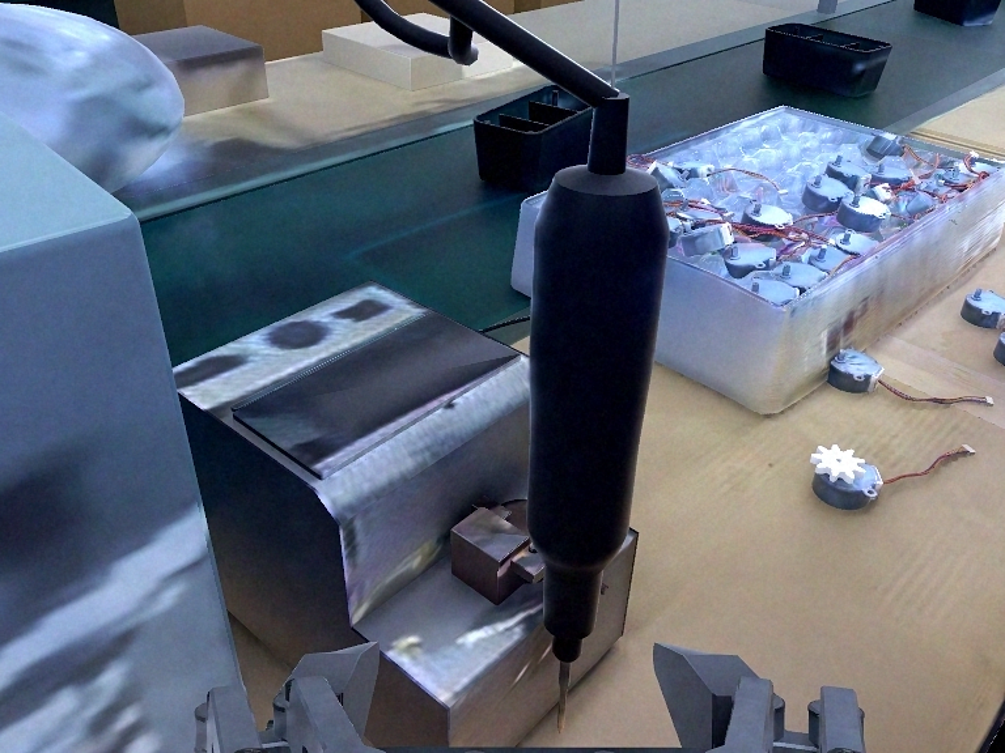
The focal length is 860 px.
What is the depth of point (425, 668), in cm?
34.6
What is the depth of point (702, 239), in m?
0.666
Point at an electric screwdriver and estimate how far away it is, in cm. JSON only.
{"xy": [597, 328], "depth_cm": 26.6}
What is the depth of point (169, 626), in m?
0.327
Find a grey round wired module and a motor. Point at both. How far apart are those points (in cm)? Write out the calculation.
Grey round wired module: at (855, 369), depth ≈ 65.4 cm
Motor: at (737, 259), depth ≈ 67.1 cm
Offset in the image plane ≈ 12.1 cm
Depth offset = 67.1 - 65.4 = 1.7 cm
Straight-line distance = √(offset in the image plane² + depth offset²) = √(12.1² + 1.7²) = 12.2 cm
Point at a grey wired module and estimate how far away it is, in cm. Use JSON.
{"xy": [890, 148], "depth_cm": 88.5}
